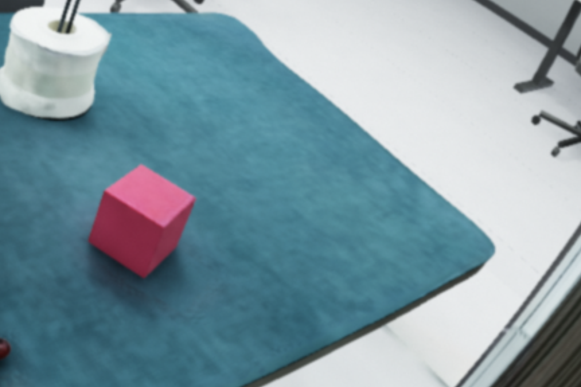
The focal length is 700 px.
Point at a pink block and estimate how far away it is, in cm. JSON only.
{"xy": [155, 203], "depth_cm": 69.1}
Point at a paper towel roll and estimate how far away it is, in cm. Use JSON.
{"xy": [32, 62], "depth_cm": 84.4}
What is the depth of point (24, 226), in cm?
70.3
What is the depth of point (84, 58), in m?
0.85
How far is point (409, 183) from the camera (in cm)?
105.5
